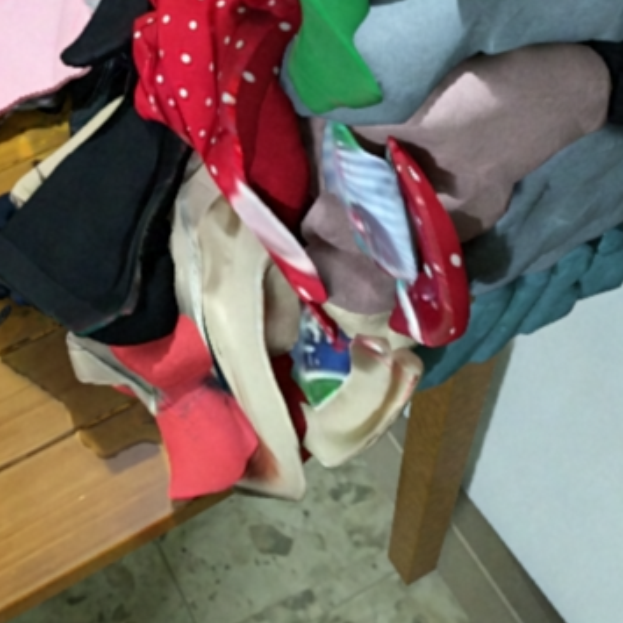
| range to the red polka dot garment near (204,93) (centimeters) | 47.5 |
| range to the point at (246,595) (centimeters) | 135.3 |
| range to the pink shirt near (7,37) (centimeters) | 83.7 |
| range to the coral red cloth near (185,399) (centimeters) | 61.5 |
